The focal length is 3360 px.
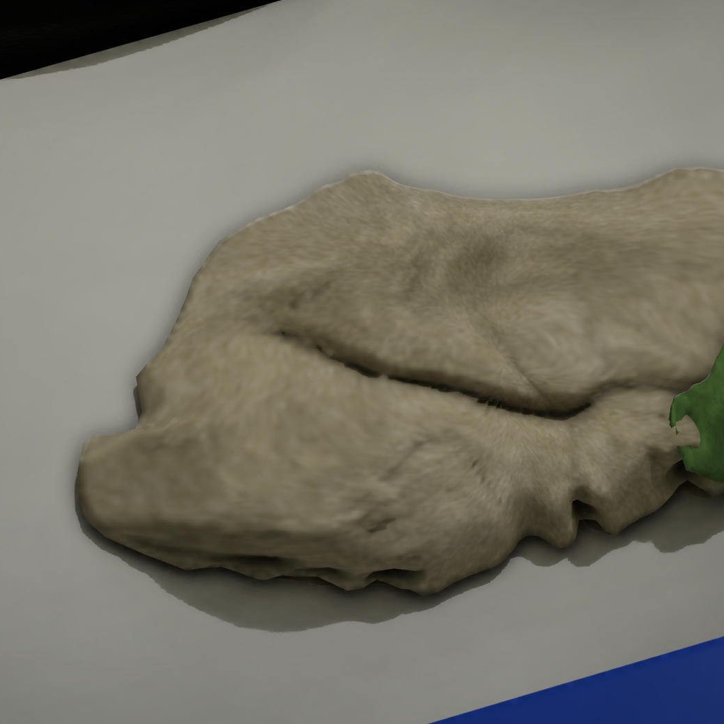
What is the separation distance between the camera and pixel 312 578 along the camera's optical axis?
2.718 ft

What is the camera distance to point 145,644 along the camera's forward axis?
823 millimetres

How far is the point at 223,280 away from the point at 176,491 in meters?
0.067

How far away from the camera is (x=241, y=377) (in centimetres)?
83.5

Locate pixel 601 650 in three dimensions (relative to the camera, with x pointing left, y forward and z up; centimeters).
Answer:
(-5.8, 81.7, -7.0)

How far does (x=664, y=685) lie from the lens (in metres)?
0.696

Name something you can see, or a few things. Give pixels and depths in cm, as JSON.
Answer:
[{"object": "beige cloth", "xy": [607, 341], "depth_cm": 83.7}]

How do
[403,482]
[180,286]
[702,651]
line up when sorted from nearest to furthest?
[702,651] → [403,482] → [180,286]

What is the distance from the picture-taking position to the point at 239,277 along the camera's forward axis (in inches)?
33.86

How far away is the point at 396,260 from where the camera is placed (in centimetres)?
84.4

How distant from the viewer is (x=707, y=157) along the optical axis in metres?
0.885

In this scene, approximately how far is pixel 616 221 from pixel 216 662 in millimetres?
152

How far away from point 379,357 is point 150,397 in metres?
0.059

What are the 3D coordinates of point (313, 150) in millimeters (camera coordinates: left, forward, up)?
(13, 891, 56)

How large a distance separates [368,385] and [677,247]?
3.45 inches

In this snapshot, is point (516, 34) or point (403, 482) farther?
point (516, 34)

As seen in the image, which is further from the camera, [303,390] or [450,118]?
[450,118]

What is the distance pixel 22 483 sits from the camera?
84.7cm
